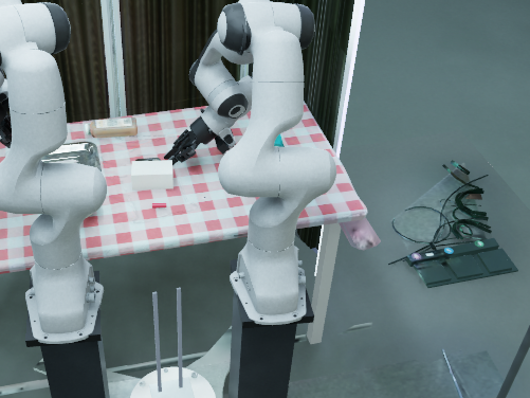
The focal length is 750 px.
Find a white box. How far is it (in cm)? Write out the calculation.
Pixel: (143, 179)
Endpoints: (131, 175), (172, 174)
Size in pixels = √((172 − 131)² + (175 − 174)²) = 41 px
Real size ≈ 11.5 cm
Distance = focal length × real size / size in pixels = 750 × 11.5 / 41 = 210.4 cm
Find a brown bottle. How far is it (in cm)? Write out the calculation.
Pixel: (105, 128)
Endpoints: (90, 129), (137, 126)
Size in pixels = √((137 − 90)² + (129 − 126)²) = 47 px
Real size ≈ 14.5 cm
Distance = focal length × real size / size in pixels = 750 × 14.5 / 47 = 231.4 cm
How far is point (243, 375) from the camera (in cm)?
199.9
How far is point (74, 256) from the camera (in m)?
1.688
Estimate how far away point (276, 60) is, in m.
1.549
